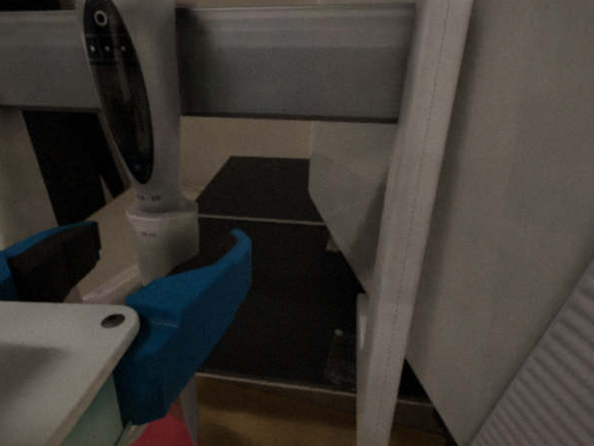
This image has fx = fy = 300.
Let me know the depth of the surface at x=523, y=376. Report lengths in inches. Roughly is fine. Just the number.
5

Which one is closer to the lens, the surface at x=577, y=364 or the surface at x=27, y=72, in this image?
surface at x=577, y=364

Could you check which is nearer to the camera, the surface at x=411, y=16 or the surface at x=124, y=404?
surface at x=124, y=404

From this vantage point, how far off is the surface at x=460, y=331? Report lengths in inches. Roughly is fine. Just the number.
7

